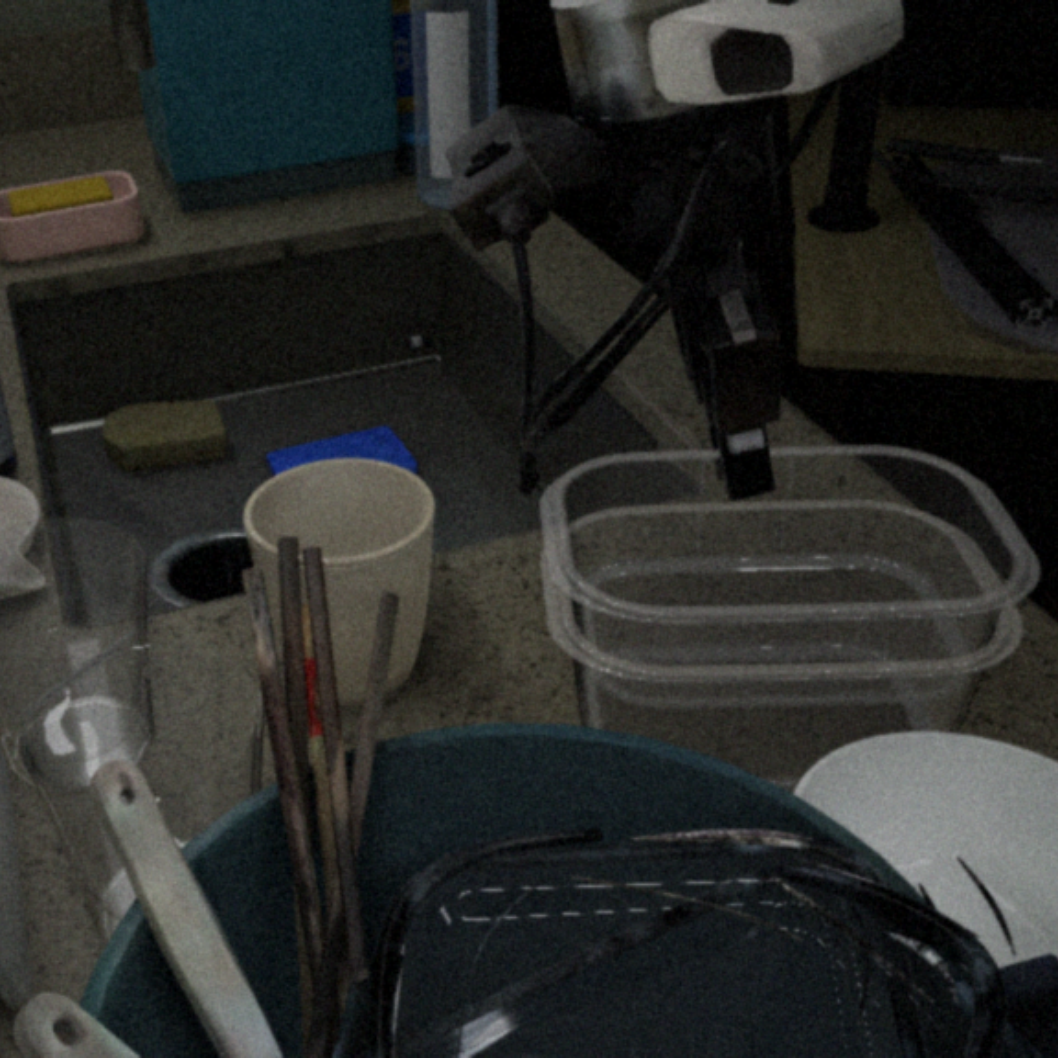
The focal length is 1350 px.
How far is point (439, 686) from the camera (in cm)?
67.0
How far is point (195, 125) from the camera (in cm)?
122.0
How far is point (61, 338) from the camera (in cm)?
119.8
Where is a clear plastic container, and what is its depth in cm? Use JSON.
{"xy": [686, 574], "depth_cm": 64.3}
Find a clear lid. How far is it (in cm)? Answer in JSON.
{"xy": [533, 888], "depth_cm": 43.5}
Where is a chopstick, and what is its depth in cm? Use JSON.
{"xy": [307, 911], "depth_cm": 43.6}
